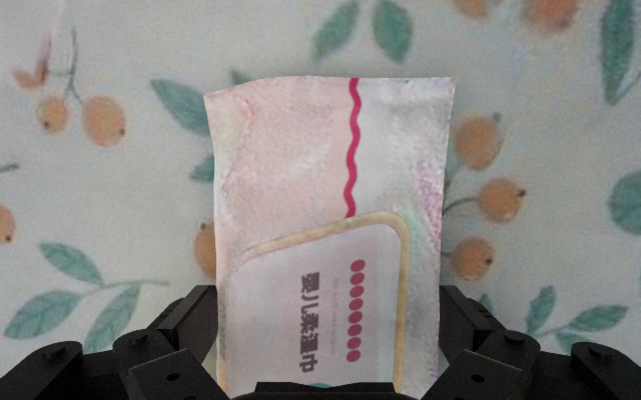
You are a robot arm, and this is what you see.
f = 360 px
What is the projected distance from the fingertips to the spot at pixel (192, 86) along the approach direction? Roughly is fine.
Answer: About 2 cm, forward only.
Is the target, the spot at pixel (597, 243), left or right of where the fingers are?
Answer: It's right for the spot at pixel (597, 243).
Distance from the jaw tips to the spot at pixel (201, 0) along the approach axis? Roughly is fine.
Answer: About 2 cm along the axis.
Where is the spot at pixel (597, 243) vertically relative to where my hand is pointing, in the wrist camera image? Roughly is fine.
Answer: 2 cm up in the tool frame.
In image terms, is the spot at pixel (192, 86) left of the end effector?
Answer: yes
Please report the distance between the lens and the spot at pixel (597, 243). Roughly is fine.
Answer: About 16 cm from the camera.
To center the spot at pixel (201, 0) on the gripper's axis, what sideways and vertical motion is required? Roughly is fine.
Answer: Move the gripper 5 cm to the left and 12 cm up.
